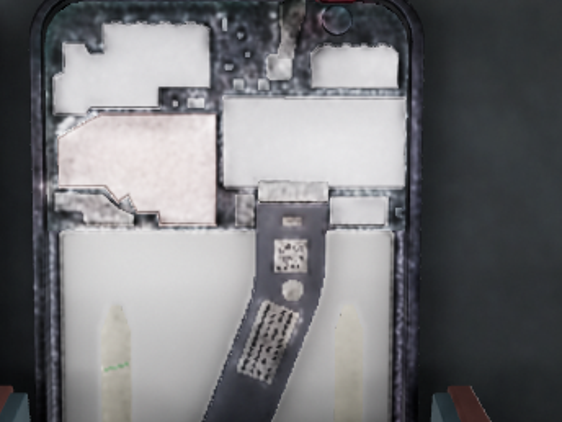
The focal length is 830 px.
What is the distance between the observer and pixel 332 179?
0.161 meters

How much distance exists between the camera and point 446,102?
0.550ft

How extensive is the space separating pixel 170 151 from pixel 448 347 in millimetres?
70

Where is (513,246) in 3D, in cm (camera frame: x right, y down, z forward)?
(4.7, 0.7, 17.2)

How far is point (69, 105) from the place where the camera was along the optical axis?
6.19 inches

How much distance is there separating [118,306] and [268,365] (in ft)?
0.105

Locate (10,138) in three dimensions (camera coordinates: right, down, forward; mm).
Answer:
(-54, -14, 165)

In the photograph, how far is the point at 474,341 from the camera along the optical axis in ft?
0.569

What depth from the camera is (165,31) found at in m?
0.157

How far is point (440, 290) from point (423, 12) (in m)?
0.056

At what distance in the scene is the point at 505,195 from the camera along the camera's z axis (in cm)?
17.0

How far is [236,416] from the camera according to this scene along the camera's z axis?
0.166m

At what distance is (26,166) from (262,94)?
0.162 ft

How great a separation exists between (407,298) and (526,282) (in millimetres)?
27

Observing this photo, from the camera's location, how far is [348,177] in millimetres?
161

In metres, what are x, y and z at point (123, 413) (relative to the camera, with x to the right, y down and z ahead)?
(-0.032, 0.040, 0.168)

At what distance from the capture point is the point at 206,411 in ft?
0.555

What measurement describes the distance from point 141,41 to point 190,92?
0.044ft
